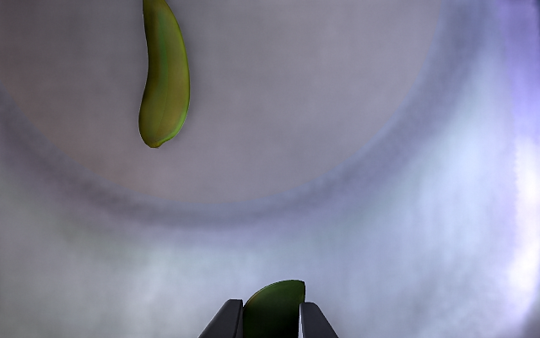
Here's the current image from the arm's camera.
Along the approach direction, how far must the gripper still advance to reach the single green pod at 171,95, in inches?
2.5
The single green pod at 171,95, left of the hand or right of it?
left
